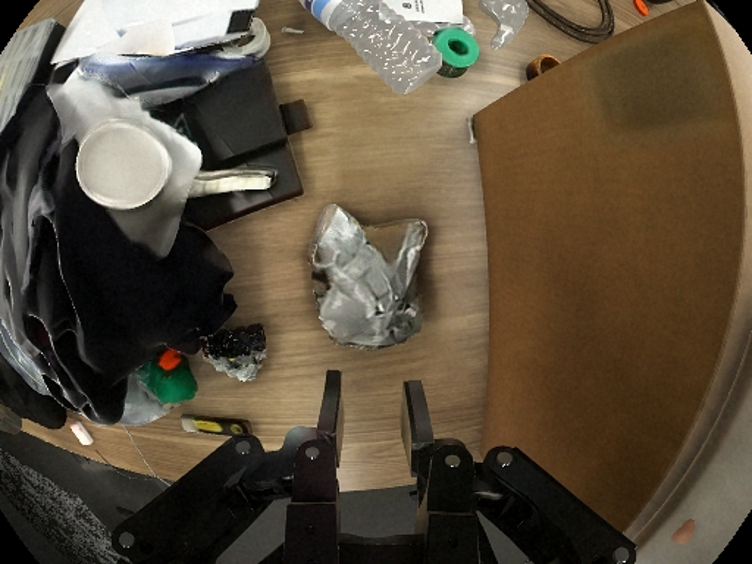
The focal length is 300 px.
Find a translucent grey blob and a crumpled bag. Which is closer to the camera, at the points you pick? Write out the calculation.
Translucent grey blob: pixel (505, 16), depth ≈ 23.2 cm
Crumpled bag: pixel (357, 259), depth ≈ 27.6 cm
Depths: 23.2 < 27.6
Answer: translucent grey blob
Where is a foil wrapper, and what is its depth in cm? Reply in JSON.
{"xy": [221, 351], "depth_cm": 27.6}
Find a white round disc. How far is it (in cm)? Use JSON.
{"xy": [128, 152], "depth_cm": 16.6}
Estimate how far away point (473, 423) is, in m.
0.38
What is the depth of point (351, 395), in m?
0.34
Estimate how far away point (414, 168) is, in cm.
28.4
